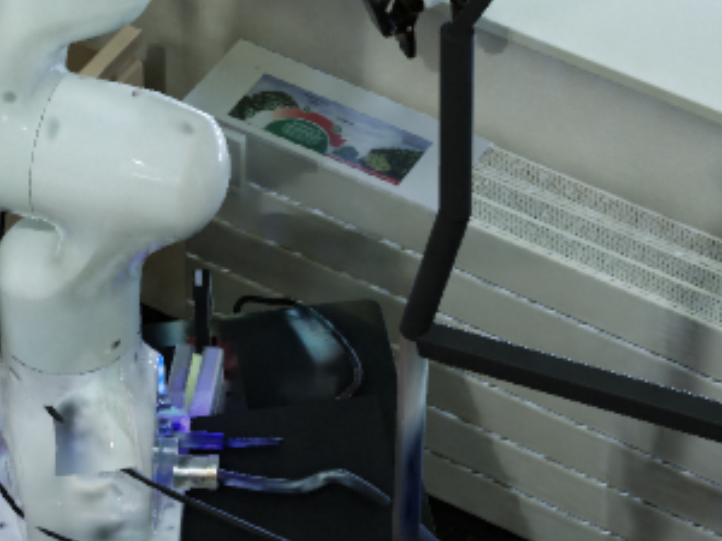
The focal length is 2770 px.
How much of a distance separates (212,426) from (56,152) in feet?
1.267

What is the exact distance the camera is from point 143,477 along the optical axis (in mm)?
2134

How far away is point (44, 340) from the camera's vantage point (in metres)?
2.100

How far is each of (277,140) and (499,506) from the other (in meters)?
0.491

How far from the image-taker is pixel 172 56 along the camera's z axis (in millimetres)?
2996

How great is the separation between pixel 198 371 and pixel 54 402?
24.0 cm

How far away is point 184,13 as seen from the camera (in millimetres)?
2941

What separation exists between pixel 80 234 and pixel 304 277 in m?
0.927

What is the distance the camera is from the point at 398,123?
2.833 meters

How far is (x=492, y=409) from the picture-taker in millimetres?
2902

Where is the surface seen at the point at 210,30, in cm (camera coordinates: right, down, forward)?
(-15.9, -25.5, 293.6)

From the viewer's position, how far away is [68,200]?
77.97 inches

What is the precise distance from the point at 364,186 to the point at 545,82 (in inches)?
8.27

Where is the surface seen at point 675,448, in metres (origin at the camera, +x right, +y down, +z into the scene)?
(0.317, 0.180, 2.790)

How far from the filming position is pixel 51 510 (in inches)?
84.19

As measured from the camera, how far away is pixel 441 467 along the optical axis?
301.0 cm

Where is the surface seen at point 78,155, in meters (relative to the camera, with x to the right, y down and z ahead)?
(-0.200, -0.082, 1.966)

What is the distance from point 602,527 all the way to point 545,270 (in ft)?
1.159
